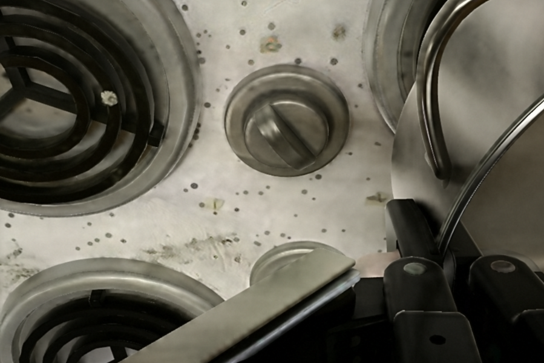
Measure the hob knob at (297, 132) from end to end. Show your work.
Actual span ≈ 3.5 cm
Opposite edges: (243, 127), (328, 135)
Apparent span = √((328 − 243)² + (135 − 127)²) = 85 px
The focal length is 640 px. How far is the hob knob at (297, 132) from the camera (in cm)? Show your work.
Depth = focal length × actual span / apparent span = 640 × 3.5 / 85 = 26.4 cm
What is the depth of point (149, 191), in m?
0.28
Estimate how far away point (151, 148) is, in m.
0.27
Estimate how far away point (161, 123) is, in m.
0.27
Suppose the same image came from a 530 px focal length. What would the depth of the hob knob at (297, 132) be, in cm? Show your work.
Depth = focal length × actual span / apparent span = 530 × 3.5 / 85 = 21.8 cm
